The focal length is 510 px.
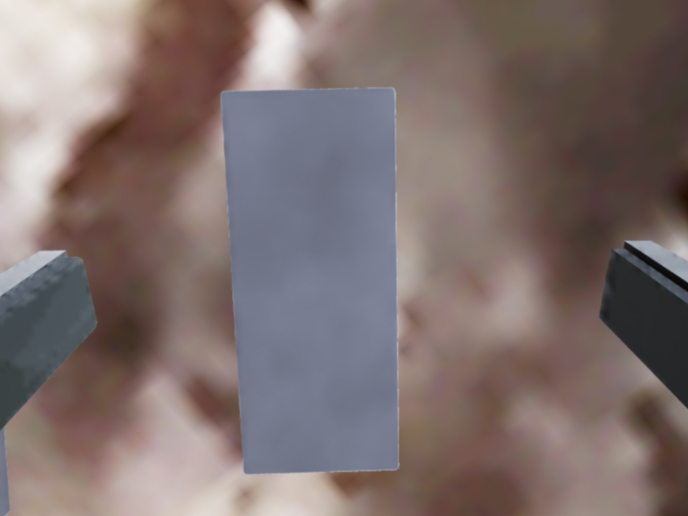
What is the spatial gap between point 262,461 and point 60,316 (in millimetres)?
67

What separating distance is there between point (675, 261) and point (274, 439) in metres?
0.09

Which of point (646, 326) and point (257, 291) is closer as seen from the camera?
point (646, 326)

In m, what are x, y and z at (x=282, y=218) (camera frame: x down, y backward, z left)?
(-0.009, -0.114, 0.014)

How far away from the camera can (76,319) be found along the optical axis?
0.255 feet

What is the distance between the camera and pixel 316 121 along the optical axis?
4.38 inches

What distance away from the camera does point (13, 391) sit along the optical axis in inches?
2.48

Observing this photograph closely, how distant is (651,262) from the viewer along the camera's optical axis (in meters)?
0.07

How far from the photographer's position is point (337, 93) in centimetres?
11.0

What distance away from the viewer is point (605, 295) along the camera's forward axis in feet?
0.26

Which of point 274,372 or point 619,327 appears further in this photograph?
point 274,372

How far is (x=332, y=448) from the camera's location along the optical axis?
122 mm

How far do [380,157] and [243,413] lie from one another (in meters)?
0.07

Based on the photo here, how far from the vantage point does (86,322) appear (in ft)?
0.26

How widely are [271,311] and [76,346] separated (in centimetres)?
4.6

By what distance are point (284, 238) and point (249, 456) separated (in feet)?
0.18

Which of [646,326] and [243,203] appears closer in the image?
[646,326]

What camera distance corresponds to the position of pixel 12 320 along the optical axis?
0.207 feet

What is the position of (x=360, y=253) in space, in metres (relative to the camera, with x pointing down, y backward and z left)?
(-0.001, -0.115, -0.004)

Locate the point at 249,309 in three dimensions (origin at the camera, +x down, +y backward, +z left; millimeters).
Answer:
(12, -117, 22)
